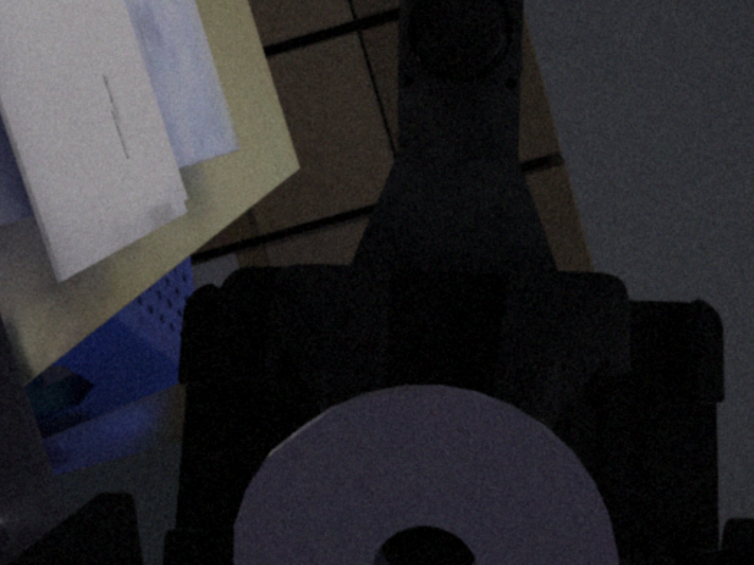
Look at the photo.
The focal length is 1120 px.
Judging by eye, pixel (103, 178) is forty-one centimetres from the camera.
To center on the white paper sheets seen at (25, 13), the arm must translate left.
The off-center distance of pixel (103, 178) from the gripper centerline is thirteen centimetres to the left.
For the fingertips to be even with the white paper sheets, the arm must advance twenty-nine centimetres.
